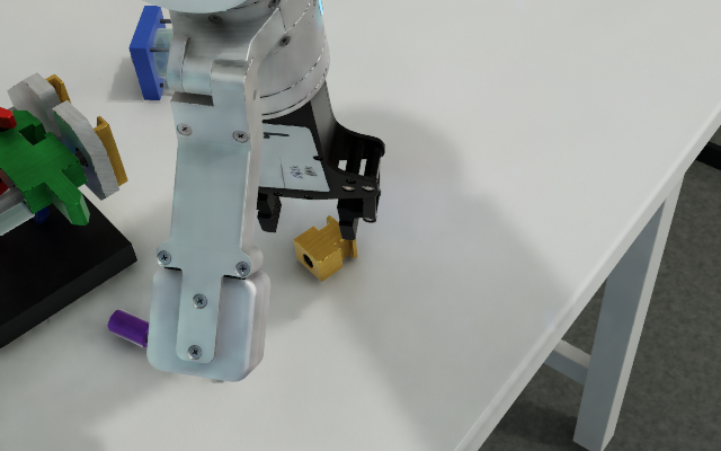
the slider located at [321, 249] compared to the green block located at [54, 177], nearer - The green block.
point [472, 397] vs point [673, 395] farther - Point [673, 395].
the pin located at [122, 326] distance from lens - 54.1 cm.
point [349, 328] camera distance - 54.7 cm.
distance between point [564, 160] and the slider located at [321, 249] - 17.2 cm.
